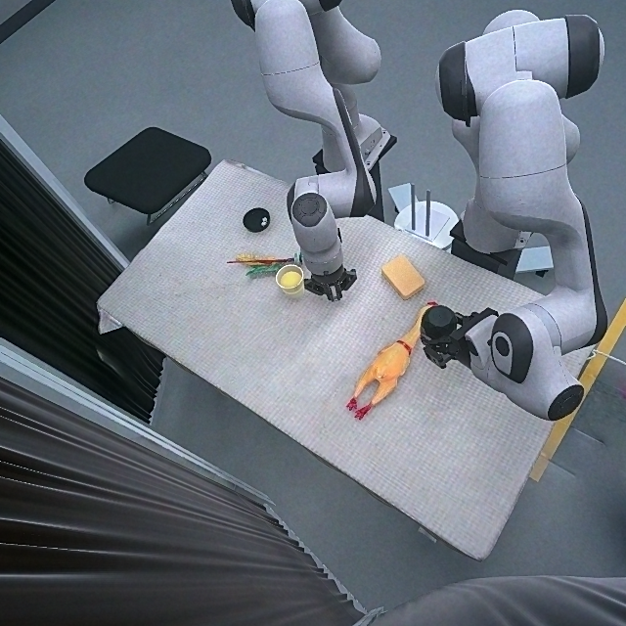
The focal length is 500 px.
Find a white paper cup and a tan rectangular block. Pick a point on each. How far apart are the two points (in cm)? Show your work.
White paper cup: at (297, 268), depth ≈ 128.5 cm
Tan rectangular block: at (390, 271), depth ≈ 127.7 cm
Difference across the image ≈ 23.9 cm
Depth difference = 128.5 − 127.7 = 0.8 cm
Total distance = √(difference across the image² + depth difference²) = √(23.9² + 0.8²) = 23.9 cm
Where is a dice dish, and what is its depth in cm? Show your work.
Location: (259, 213)
Edges: (243, 224), (269, 215)
Apparent span = √((269 − 243)² + (224 − 215)²) = 28 px
Physical span ≈ 8.1 cm
Depth = focal length × physical span ÷ apparent span = 500 × 8.1 ÷ 28 = 144.6 cm
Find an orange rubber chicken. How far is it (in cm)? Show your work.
Location: (386, 363)
Edges: (380, 350), (407, 367)
Apparent span = √((407 − 380)² + (367 − 350)²) = 32 px
Physical span ≈ 7.3 cm
Depth = focal length × physical span ÷ apparent span = 500 × 7.3 ÷ 32 = 114.1 cm
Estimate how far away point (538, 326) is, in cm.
73.6
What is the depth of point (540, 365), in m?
0.739
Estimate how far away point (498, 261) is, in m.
1.270
